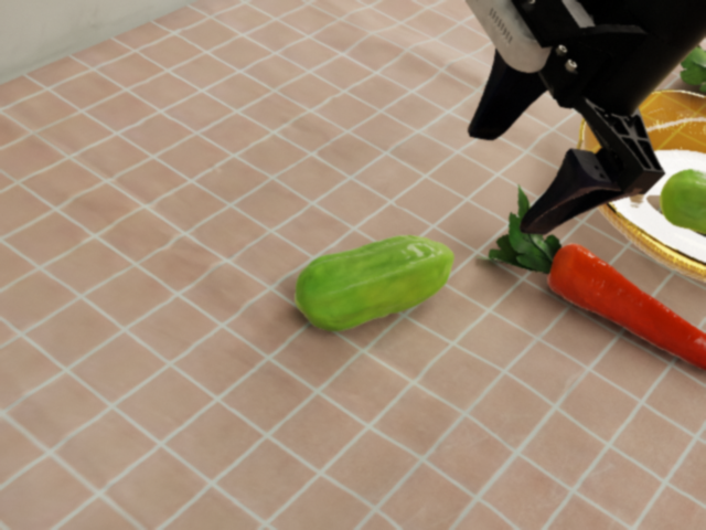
The spot at pixel (100,400) sits 0.615 metres from the camera.
From the look of it, the spot at pixel (400,184) is 0.819 metres from the camera.
The scene depth at the spot at pixel (270,441) is 0.613 metres.
The actual distance between the spot at pixel (400,184) and the spot at pixel (100,400) is close to 0.309 metres.
The distance between the lens and the spot at pixel (59,427) is 0.595 metres.
